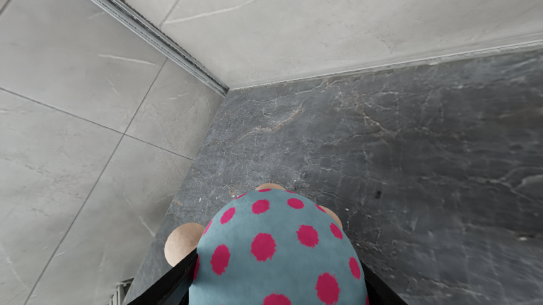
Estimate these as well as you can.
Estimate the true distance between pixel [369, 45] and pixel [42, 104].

My estimate is 67.7 cm.

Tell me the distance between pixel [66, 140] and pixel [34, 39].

I'd say 21.8 cm.

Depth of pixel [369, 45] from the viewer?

Maybe 26.0 cm.

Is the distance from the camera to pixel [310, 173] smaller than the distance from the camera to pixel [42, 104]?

yes

